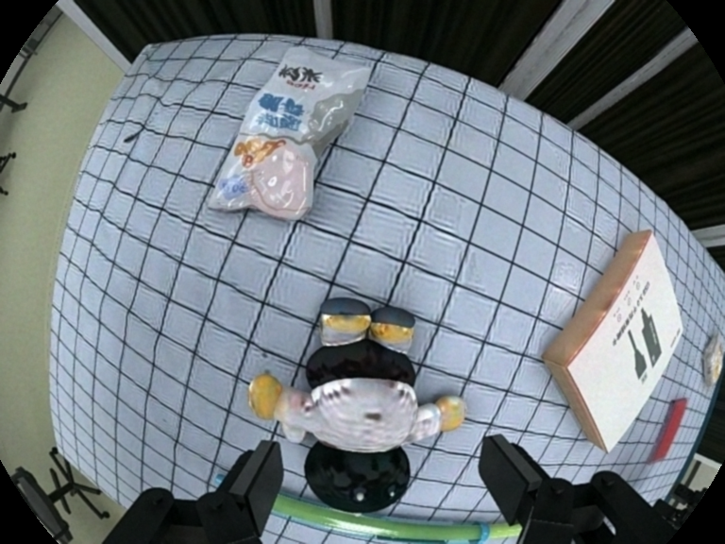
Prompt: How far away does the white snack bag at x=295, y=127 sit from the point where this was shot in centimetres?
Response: Approx. 21.0 cm

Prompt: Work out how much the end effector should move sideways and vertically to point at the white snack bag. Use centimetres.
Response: Left 6.5 cm, then up 20.1 cm

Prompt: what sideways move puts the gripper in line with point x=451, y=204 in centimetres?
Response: Right 7.0 cm

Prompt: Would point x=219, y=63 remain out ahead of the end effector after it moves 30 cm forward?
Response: No

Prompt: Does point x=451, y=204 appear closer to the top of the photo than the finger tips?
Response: Yes

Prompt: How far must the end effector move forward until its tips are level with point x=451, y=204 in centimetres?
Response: Approx. 13.0 cm

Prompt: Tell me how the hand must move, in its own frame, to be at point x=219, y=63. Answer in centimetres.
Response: Left 17.7 cm, then up 32.5 cm, then forward 12.8 cm

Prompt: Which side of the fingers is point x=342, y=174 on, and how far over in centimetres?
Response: Left 2.6 cm

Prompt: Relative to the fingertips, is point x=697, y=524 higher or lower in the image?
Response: Lower

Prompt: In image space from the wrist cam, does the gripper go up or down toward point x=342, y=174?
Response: Up

